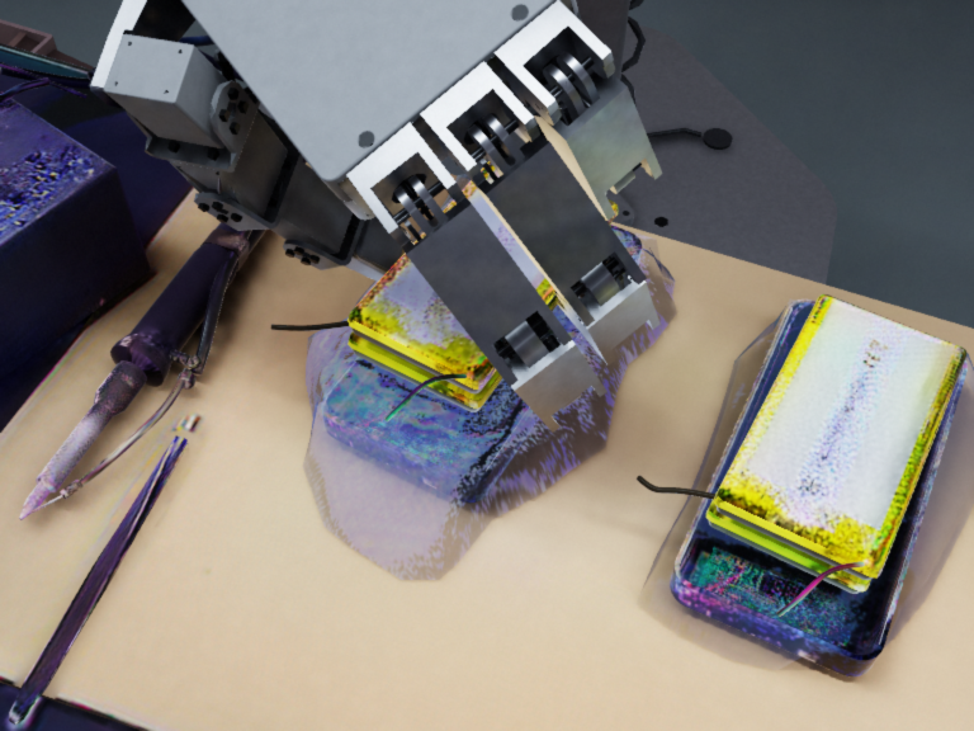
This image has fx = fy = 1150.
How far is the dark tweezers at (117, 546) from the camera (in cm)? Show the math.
True span: about 12.2 cm
Edge pixels: (12, 723), (183, 438)
Span in pixels = sqrt((183 - 12)^2 + (723 - 438)^2) = 332 px
Depth = focal length * true span / span in pixels = 1150 * 12.2 / 332 = 42.3 cm
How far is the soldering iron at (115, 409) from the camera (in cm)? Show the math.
True span: about 15.3 cm
Edge pixels: (21, 520), (248, 255)
Span in pixels = sqrt((248 - 21)^2 + (520 - 255)^2) = 349 px
Depth = focal length * true span / span in pixels = 1150 * 15.3 / 349 = 50.4 cm
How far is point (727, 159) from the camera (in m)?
1.091
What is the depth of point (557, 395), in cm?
39.1
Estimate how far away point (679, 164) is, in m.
1.086
